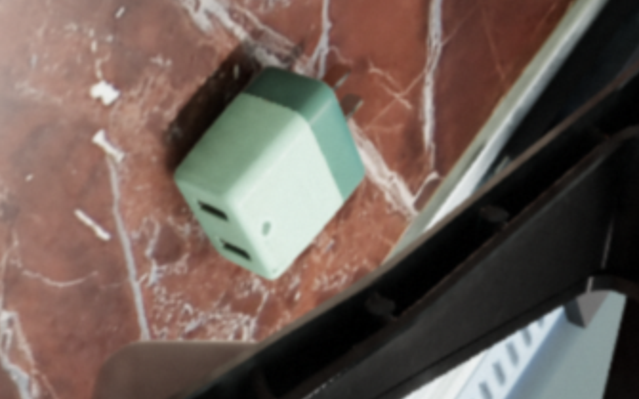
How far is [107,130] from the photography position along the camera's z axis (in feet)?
0.91

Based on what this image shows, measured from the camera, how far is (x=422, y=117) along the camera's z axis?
15.21 inches

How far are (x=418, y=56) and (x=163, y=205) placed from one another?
0.12 metres

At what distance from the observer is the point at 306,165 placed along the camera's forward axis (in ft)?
0.98

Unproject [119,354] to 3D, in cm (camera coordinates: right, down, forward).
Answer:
(-2.0, 1.5, 10.7)

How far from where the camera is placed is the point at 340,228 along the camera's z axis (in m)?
0.37

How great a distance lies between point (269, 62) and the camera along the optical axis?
0.32m

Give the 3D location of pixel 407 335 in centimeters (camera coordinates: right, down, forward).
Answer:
(0.8, 1.2, 10.0)

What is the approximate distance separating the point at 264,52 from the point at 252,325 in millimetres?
90

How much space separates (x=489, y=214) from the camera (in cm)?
10.9

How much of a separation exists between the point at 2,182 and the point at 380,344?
178mm

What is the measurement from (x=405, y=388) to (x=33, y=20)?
0.17 metres

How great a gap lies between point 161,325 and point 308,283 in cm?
6.6

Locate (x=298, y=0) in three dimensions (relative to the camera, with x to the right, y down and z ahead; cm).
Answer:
(-0.6, -5.7, 31.7)

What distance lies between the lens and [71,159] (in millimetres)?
270

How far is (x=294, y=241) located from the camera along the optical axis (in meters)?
0.31

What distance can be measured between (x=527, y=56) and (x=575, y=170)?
1.074 feet

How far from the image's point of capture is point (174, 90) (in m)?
0.29
